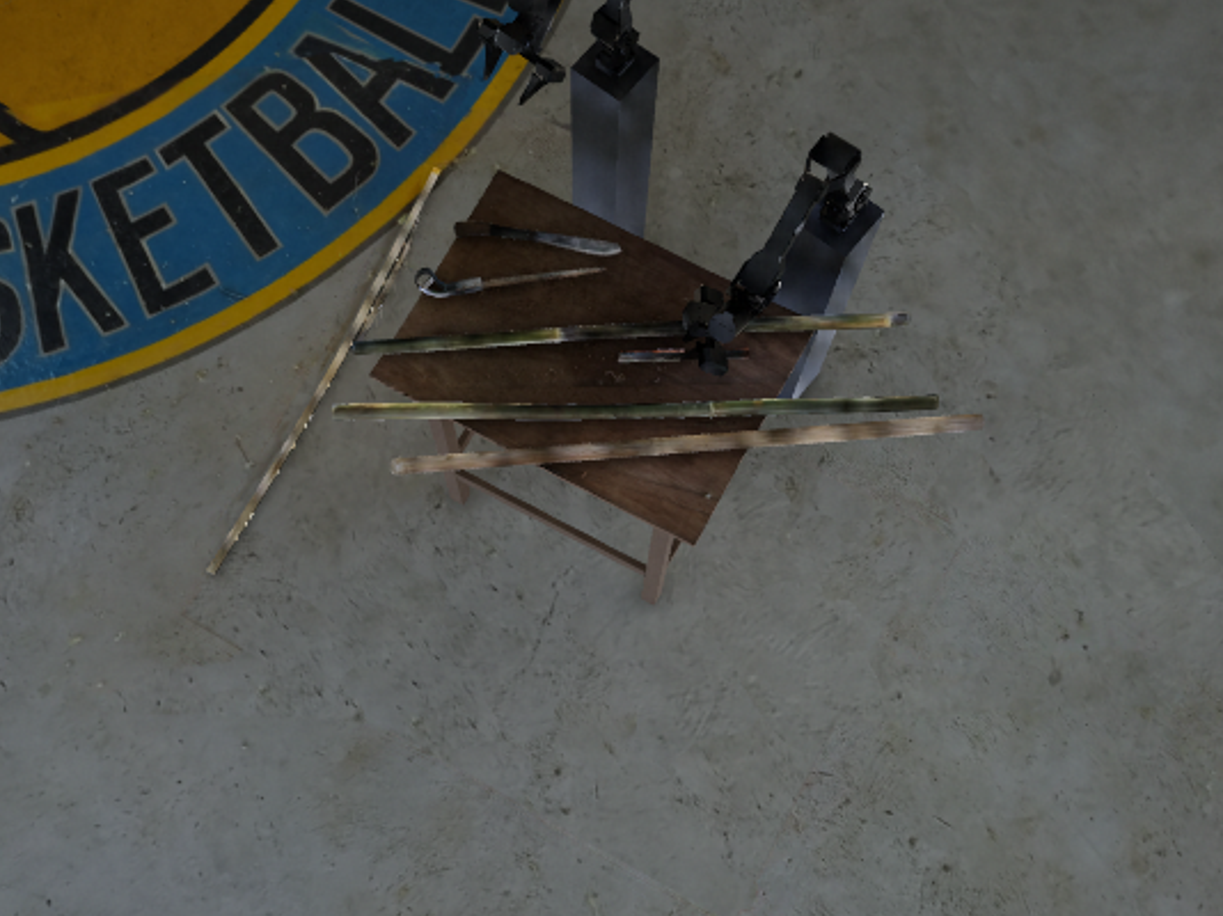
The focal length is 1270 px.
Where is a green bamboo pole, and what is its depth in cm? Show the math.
Pixel: (681, 411)
Edge pixels: (332, 413), (938, 404)
Span in pixels = sqrt((938 - 332)**2 + (413 - 404)**2) = 606 px
Actual span ~ 123.7 cm
Distance from the camera = focal length * actual span / span in pixels = 1270 * 123.7 / 606 = 259.2 cm
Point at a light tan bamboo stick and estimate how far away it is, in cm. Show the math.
Pixel: (516, 459)
Edge pixels: (389, 467), (984, 421)
Span in pixels = sqrt((984 - 389)**2 + (467 - 421)**2) = 597 px
Actual span ~ 119.7 cm
Distance from the camera = focal length * actual span / span in pixels = 1270 * 119.7 / 597 = 254.6 cm
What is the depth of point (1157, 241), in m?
3.486
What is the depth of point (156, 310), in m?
3.577
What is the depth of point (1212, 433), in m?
3.354
